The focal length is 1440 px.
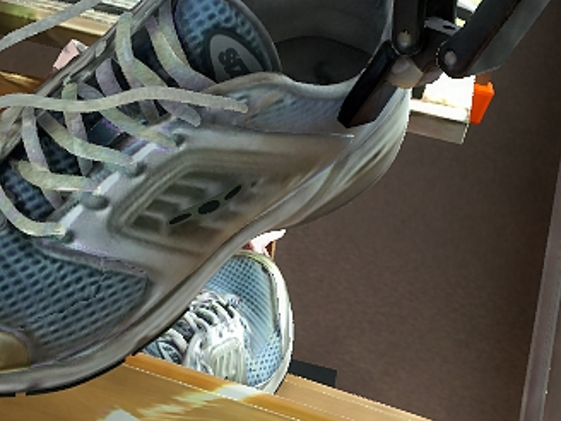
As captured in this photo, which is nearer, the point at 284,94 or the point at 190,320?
the point at 284,94

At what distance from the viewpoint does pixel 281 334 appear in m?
1.122

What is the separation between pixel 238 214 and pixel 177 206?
0.095 feet

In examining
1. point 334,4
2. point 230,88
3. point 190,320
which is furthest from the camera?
point 190,320

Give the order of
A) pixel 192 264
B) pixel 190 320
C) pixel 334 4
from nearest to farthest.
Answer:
pixel 192 264, pixel 334 4, pixel 190 320

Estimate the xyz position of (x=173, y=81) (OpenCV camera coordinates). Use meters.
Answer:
(-0.038, -0.046, 0.514)

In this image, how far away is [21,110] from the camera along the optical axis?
517 mm

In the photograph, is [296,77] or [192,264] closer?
[192,264]

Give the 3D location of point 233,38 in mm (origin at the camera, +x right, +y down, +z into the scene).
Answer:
(-17, -60, 510)

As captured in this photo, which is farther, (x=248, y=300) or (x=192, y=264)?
(x=248, y=300)

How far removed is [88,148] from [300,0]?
0.439 feet

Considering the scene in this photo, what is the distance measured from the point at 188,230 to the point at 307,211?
7.4cm

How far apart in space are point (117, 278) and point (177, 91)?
7.7cm

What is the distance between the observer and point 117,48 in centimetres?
50.3

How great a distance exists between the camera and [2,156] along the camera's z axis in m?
0.510

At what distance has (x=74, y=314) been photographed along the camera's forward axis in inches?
20.32

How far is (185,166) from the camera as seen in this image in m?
0.515

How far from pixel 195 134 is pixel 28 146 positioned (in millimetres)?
59

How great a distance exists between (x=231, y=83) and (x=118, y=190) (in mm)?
55

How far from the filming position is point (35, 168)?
507 millimetres

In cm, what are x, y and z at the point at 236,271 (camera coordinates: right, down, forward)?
(-3.4, 4.8, 113.7)

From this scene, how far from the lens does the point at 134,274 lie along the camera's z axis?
0.522 m

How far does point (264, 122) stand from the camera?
20.40 inches
